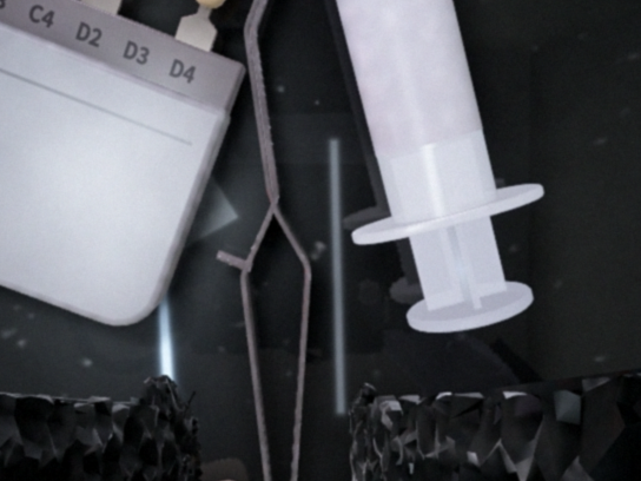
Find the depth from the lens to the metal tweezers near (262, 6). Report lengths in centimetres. Roughly 11.6 centimetres.
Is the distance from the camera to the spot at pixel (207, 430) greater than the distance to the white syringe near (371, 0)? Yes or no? yes
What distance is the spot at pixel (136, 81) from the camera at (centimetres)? 11.4 centimetres.
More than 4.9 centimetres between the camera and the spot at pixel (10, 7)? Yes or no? yes
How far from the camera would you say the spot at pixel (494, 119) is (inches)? Roughly 5.0 inches.
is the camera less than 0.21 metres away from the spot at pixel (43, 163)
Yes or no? yes
